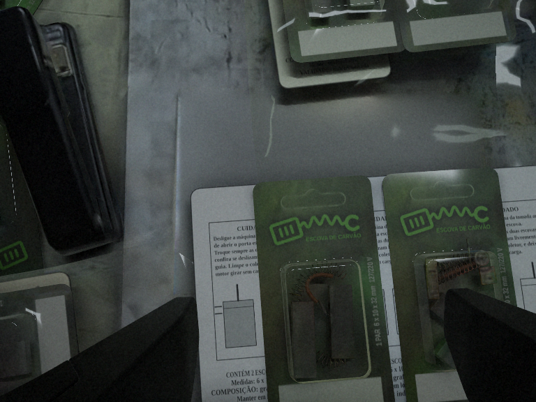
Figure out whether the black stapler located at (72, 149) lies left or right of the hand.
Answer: left
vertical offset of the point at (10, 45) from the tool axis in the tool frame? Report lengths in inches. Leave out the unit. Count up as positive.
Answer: 2.3
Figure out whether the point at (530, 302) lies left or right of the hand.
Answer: right
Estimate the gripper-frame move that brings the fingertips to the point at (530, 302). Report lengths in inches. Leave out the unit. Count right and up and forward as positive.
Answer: 4.2, -2.2, 4.6
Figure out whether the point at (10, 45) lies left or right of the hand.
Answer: left
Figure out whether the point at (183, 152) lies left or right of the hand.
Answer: left
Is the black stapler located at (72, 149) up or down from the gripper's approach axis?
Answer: up
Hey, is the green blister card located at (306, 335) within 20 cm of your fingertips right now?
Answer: yep
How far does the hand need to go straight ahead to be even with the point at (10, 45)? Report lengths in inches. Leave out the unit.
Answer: 4.8
